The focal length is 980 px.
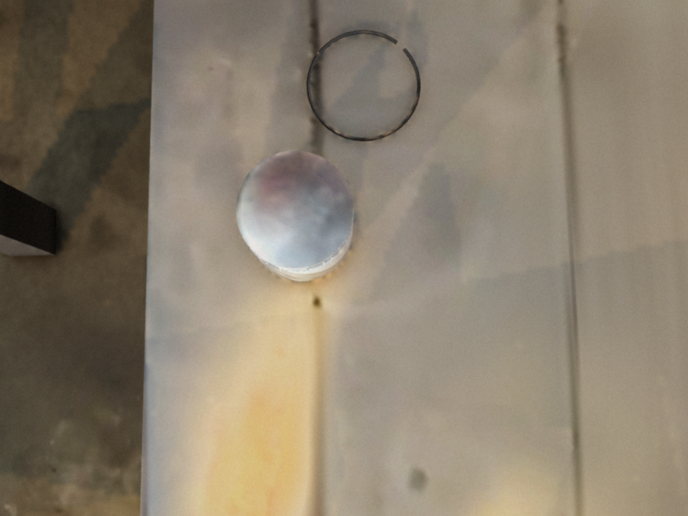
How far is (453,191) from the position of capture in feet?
1.672

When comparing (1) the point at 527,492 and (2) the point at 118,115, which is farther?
(2) the point at 118,115

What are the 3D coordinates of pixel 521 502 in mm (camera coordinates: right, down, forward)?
(89, 123, 493)

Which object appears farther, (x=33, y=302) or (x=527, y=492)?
(x=33, y=302)

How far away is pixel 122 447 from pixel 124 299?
0.523 feet

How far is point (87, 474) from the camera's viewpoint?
1.058 m

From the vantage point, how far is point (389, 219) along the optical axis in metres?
0.508

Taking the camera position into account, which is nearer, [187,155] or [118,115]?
[187,155]

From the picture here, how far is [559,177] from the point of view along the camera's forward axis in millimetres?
510

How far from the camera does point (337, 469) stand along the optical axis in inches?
19.47

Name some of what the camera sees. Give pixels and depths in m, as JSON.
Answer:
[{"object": "grey piston", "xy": [296, 190], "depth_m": 0.435}, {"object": "piston ring", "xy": [321, 120], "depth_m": 0.511}]

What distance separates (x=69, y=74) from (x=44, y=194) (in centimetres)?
13.9

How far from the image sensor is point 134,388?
106.2 centimetres

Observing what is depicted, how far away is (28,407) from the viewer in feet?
3.518

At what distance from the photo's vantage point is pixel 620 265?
0.506 meters

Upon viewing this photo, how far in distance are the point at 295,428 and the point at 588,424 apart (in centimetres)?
14.9

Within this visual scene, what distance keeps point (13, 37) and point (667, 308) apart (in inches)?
34.18

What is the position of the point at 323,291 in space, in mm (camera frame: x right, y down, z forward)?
(-10, 17, 504)
